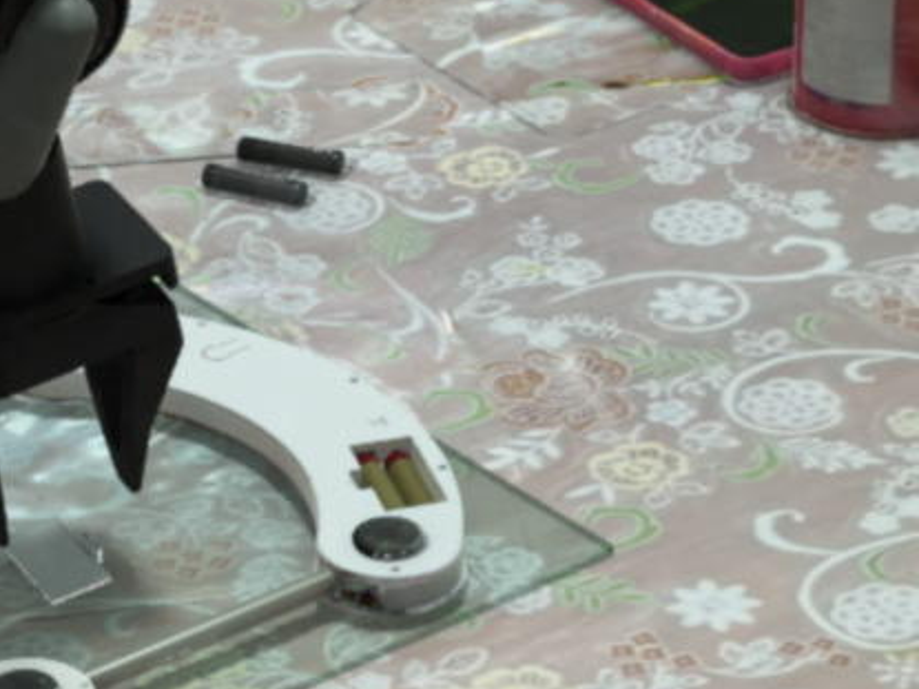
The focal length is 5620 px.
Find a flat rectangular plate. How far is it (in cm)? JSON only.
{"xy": [56, 574], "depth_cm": 196.1}
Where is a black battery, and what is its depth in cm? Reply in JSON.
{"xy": [286, 189], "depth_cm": 220.3}
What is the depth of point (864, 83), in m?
2.227
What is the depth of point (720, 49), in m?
2.288
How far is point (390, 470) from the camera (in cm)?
200.1
